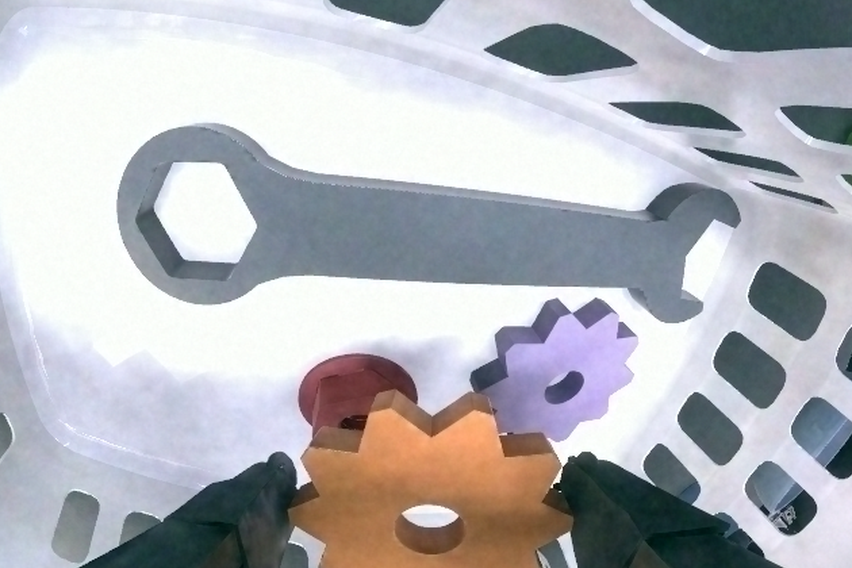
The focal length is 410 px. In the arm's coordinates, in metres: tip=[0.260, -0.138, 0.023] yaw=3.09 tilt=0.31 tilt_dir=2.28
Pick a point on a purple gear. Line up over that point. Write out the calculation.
Purple gear: pixel (530, 365)
Spot straight below the gripper: (406, 376)
Error right in the image ≈ 0.032 m
Error up in the image ≈ 0.003 m
Image right, in the arm's axes = (cos(yaw), sin(yaw)) = (cos(3.09), sin(3.09)) = (-0.999, 0.052)
Image up, in the arm's axes = (-sin(yaw), cos(yaw)) = (-0.052, -0.999)
Move = error right × image right + error up × image up = 0.032 × (-0.999, 0.052) + 0.003 × (-0.052, -0.999) = (-0.032, -0.001) m
New position = tip + move = (0.260, -0.138) + (-0.032, -0.001) = (0.228, -0.139) m
Length of the move = √((-0.032)² + (-0.001)²) = 0.032 m
Already lined up (within 0.02 m)? 0.032 ≥ 0.02, so no
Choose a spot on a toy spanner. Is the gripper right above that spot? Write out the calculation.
Toy spanner: pixel (332, 214)
Spot straight below the gripper: (406, 376)
Error right in the image ≈ -0.014 m
Error up in the image ≈ 0.048 m
Image right, in the arm's axes = (cos(yaw), sin(yaw)) = (cos(3.09), sin(3.09)) = (-0.999, 0.052)
Image up, in the arm's axes = (-sin(yaw), cos(yaw)) = (-0.052, -0.999)
Move = error right × image right + error up × image up = -0.014 × (-0.999, 0.052) + 0.048 × (-0.052, -0.999) = (0.011, -0.049) m
New position = tip + move = (0.260, -0.138) + (0.011, -0.049) = (0.271, -0.187) m
Length of the move = √(0.011² + (-0.049)²) = 0.050 m
Lined up (within 0.02 m)? 0.050 ≥ 0.02, so no
